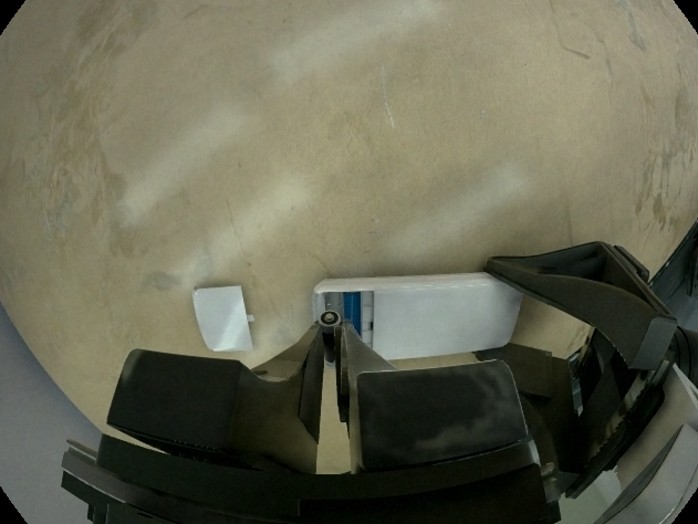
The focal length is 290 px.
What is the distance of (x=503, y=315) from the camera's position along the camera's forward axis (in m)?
0.164

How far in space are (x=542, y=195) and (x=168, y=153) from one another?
0.239m

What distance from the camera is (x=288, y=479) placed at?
0.024 meters

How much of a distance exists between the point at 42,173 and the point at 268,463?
0.271m

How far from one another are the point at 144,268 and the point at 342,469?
10.38 inches

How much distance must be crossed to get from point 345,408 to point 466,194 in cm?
13.5

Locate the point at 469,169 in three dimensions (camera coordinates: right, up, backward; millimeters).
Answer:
(71, 54, -152)

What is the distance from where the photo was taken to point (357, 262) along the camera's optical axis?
168mm

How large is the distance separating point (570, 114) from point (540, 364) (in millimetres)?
174

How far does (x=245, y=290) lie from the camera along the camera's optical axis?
0.557 ft

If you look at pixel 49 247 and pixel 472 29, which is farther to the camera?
pixel 49 247

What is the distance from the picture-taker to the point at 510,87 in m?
0.134

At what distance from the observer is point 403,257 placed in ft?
0.551

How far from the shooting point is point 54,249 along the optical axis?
14.9 centimetres

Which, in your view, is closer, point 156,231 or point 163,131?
point 163,131

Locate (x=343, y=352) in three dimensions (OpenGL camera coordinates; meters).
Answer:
(-0.002, -0.031, -0.094)

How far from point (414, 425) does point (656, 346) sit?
0.099 meters

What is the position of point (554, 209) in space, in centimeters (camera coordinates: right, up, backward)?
(14.4, 3.7, -16.2)

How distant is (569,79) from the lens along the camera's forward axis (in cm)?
13.0

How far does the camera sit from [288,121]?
0.454ft

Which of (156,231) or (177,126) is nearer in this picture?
(177,126)
